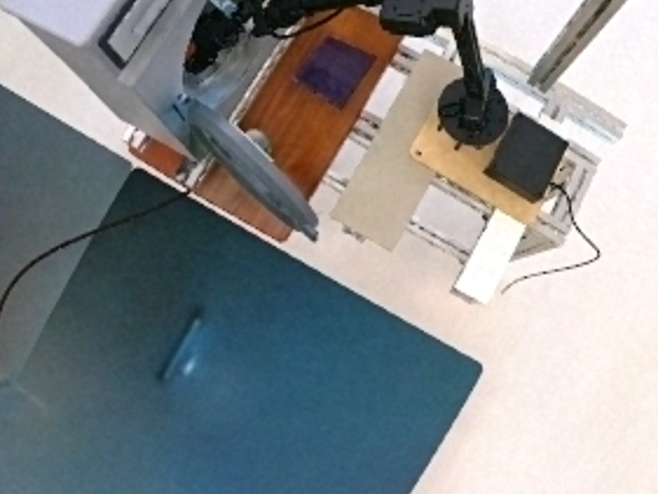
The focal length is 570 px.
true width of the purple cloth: 102 mm
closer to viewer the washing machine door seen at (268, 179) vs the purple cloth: the washing machine door
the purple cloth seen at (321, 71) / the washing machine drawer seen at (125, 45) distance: 472 mm
